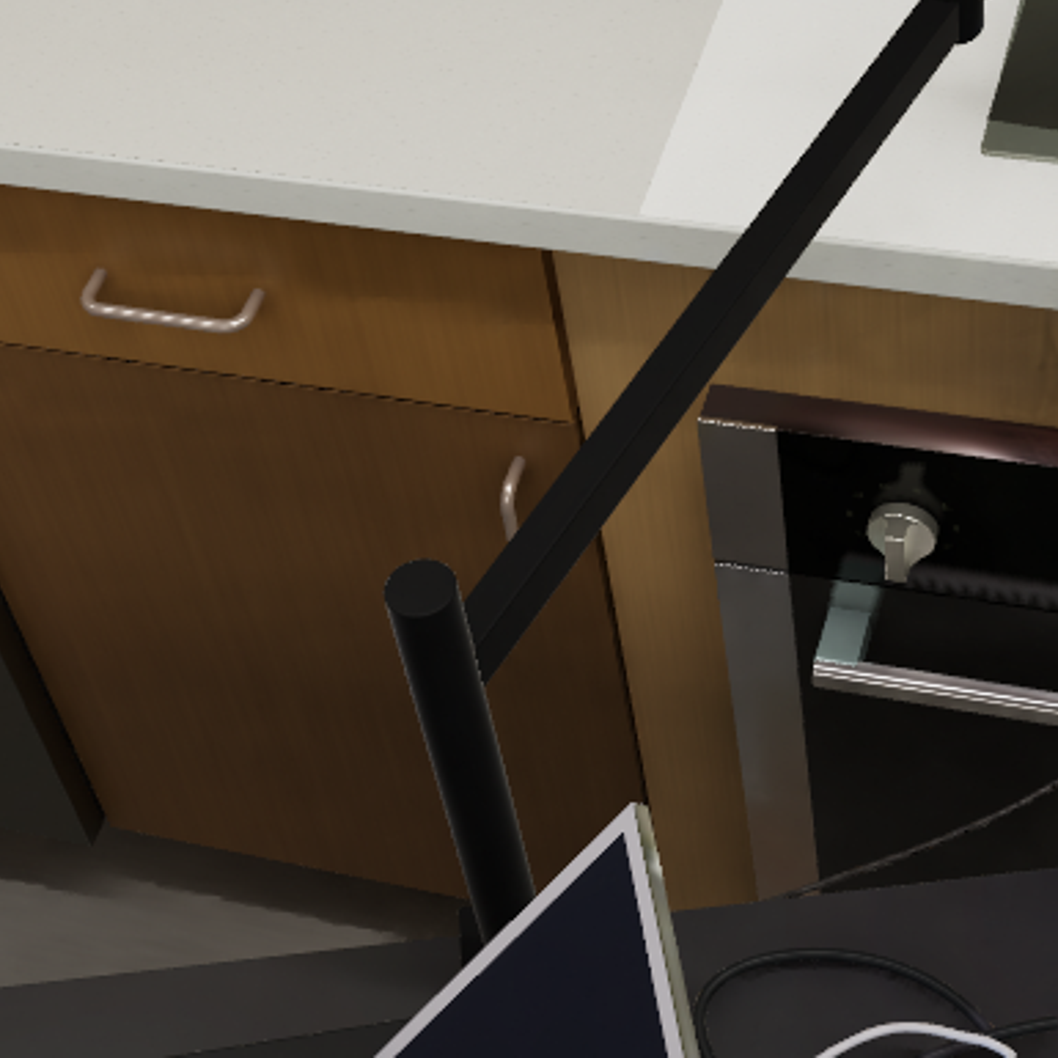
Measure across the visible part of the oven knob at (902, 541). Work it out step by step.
Physical size ≈ 4.5 cm
Endpoints: (902, 500), (902, 582)
Size in pixels = 582 − 500 = 82 px
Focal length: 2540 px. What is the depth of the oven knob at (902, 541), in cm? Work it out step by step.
Distance from the camera = focal length × physical size ÷ size in pixels = 2540 × 4.5 ÷ 82 = 139.4 cm
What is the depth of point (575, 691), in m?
1.671
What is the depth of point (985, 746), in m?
1.524
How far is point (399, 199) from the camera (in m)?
1.339
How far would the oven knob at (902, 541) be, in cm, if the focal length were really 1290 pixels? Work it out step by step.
Distance from the camera = focal length × physical size ÷ size in pixels = 1290 × 4.5 ÷ 82 = 70.8 cm
